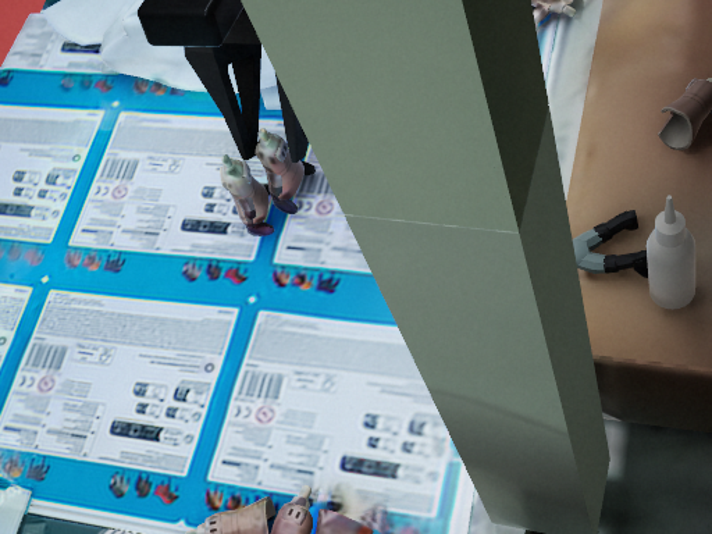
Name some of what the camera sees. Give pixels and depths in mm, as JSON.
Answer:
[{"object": "hollow toy component", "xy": [680, 139], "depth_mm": 611}, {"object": "toy legs", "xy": [590, 260], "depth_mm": 581}, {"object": "white squeeze bottle", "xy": [680, 274], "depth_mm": 538}]

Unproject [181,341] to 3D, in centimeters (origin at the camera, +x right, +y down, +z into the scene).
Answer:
(-10.5, 4.5, 69.8)

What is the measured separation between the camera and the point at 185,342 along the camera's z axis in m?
0.70

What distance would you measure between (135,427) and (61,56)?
313mm

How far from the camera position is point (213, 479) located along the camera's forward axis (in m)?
0.65

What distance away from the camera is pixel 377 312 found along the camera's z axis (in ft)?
2.21

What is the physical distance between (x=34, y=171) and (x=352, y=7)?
584 mm

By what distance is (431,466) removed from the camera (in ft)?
2.03

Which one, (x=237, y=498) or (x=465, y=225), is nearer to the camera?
(x=465, y=225)

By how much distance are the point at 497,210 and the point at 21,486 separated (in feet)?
1.47

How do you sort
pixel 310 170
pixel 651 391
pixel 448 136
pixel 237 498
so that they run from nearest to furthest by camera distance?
pixel 448 136 → pixel 651 391 → pixel 237 498 → pixel 310 170

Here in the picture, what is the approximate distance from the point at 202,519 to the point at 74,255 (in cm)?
21.0

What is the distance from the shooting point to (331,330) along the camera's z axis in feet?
2.22

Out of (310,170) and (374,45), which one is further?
(310,170)

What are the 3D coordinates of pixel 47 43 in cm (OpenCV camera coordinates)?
(-22.8, -16.5, 85.6)

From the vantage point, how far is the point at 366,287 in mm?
684

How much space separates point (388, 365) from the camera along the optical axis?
65.5 centimetres

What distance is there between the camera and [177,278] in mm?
721
